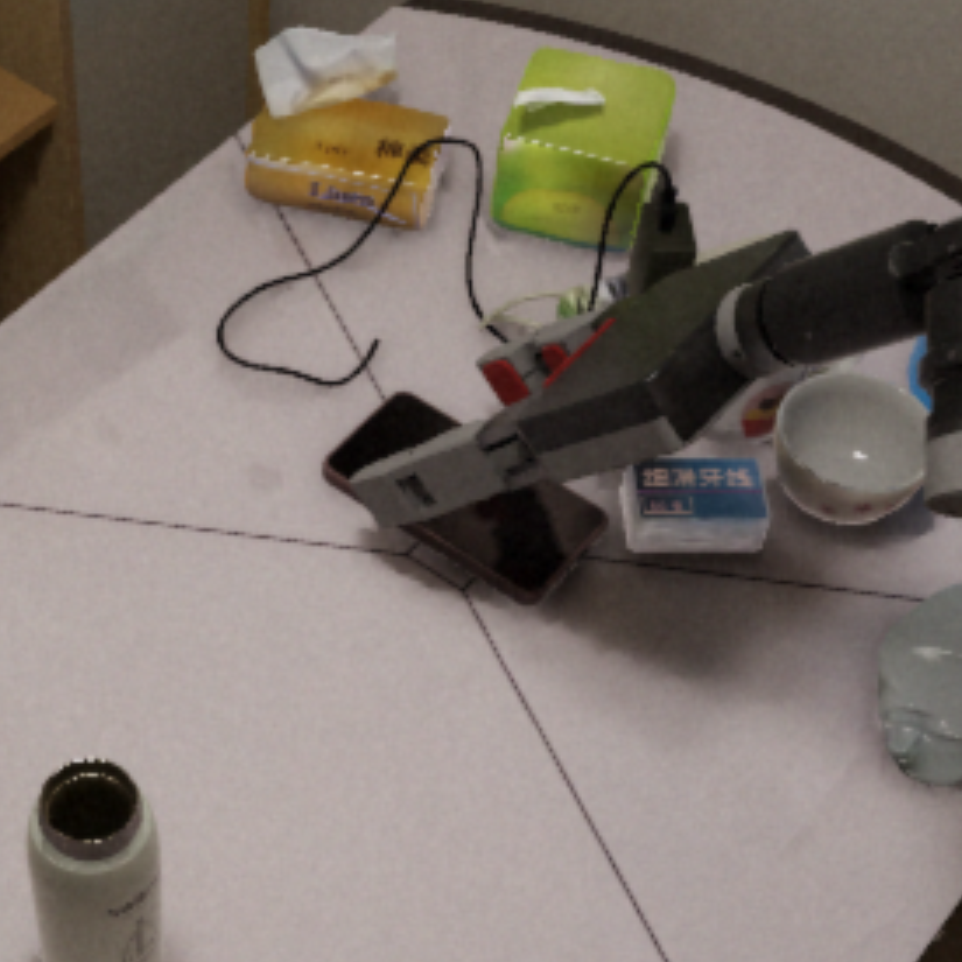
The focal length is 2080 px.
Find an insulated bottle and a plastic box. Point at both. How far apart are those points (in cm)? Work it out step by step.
Insulated bottle: pixel (110, 848), depth ≈ 97.7 cm
Plastic box: pixel (687, 498), depth ≈ 126.4 cm
Gap in the image plane ≈ 38.5 cm
Depth gap = 126.4 − 97.7 = 28.7 cm
Straight-line distance = √(gap in the image plane² + depth gap²) = √(38.5² + 28.7²) = 48.0 cm
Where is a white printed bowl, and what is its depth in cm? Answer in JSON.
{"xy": [848, 442], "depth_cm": 131.7}
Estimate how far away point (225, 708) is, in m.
1.211
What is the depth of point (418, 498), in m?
1.193
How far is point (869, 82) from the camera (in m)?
1.742
